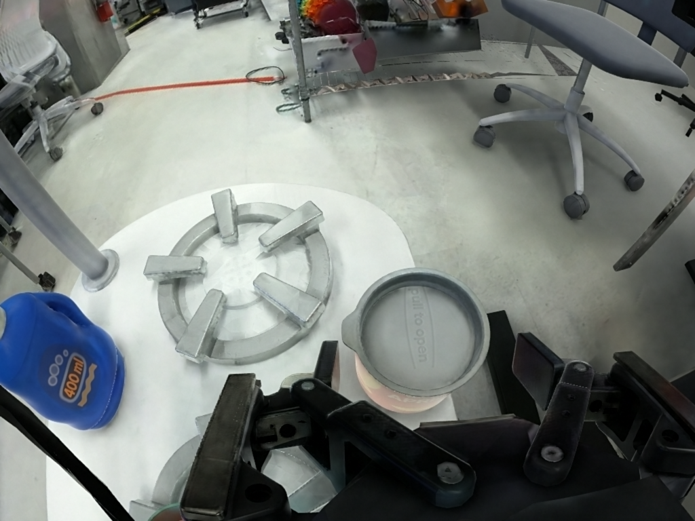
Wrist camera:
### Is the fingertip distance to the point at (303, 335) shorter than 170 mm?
Yes.

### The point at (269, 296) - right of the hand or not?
No.

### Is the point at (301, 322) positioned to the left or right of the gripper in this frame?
Left.

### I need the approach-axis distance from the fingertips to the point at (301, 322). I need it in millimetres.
Approximately 30 mm.

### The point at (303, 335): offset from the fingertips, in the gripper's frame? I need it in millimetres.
Left: 68 mm, down: 15 mm, forward: 43 mm.

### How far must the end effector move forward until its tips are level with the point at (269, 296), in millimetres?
Approximately 39 mm.

